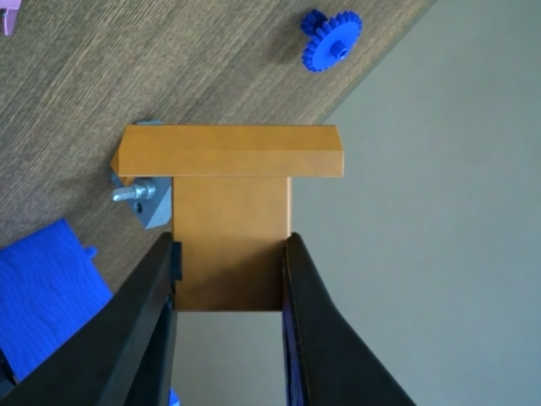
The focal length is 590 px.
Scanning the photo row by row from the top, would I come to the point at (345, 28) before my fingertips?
yes
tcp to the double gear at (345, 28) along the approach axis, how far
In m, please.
about 0.381 metres
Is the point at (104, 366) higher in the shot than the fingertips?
no
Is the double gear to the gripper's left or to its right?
right
